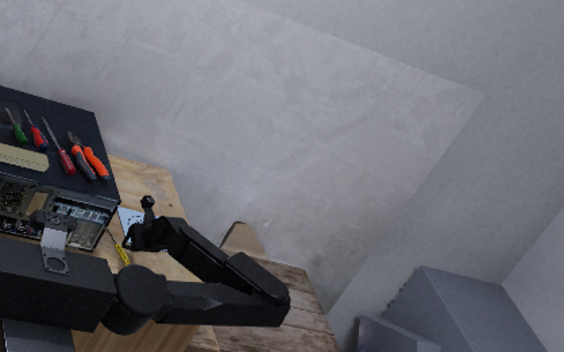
* **range delta the point at 552,265 minus the point at 518,53:** 1.7 ft
* **range delta the point at 539,112 minus the point at 232,281:** 3.7 ft
* **depth of the point at 490,340:** 11.7 ft
* **the point at 231,189 z distance from camera:** 10.8 ft
